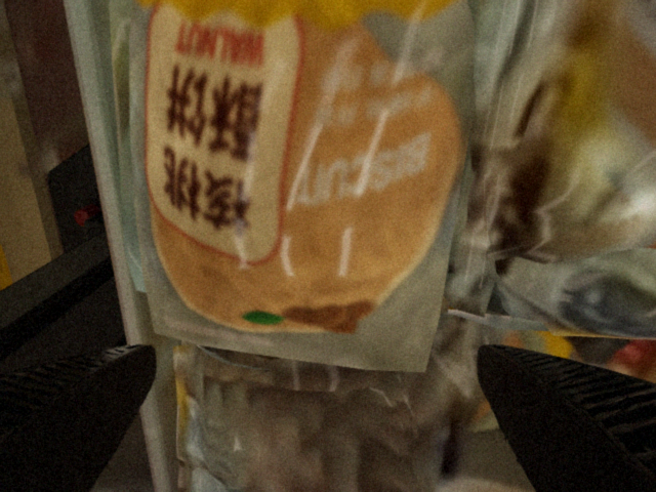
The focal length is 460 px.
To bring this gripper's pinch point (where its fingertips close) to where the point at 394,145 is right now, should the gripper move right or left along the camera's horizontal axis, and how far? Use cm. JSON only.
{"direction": "right", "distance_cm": 2.2}

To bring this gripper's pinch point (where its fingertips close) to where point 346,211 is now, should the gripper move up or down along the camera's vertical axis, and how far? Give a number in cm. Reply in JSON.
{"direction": "up", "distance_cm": 3.9}

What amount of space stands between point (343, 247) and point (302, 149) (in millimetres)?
30

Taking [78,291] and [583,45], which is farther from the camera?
[78,291]

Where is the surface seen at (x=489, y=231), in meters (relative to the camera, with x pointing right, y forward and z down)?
(0.053, 0.152, -0.005)

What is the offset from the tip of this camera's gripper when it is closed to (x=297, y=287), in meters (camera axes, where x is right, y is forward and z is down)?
(-0.006, -0.017, -0.017)

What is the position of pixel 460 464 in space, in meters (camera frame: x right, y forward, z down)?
(0.053, 0.185, 0.087)

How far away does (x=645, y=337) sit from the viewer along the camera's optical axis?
0.467ft

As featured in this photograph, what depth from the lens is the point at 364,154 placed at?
12.7 cm

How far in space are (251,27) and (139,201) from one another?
7.0 cm

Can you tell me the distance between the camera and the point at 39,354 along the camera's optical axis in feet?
1.83

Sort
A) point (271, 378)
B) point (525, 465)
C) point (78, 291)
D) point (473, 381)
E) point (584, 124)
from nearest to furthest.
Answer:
1. point (525, 465)
2. point (584, 124)
3. point (473, 381)
4. point (271, 378)
5. point (78, 291)

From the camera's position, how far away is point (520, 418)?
0.357 ft

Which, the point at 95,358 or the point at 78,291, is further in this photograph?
the point at 78,291

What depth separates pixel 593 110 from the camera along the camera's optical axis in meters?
0.13

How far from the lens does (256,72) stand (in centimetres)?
13.3

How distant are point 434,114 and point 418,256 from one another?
1.62 inches

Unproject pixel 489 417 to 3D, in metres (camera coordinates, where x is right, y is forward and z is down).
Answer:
(0.061, 0.177, 0.065)

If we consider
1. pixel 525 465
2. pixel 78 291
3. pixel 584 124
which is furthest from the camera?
pixel 78 291

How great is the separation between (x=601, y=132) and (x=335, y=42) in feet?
0.25

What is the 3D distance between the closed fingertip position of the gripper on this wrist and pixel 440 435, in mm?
72

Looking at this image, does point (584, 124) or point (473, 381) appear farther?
point (473, 381)

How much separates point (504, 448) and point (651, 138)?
12.3 centimetres

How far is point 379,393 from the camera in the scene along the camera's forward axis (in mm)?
183

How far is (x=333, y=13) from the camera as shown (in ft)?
0.43

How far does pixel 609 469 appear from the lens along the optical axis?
7.7cm

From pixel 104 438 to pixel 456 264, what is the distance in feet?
0.38
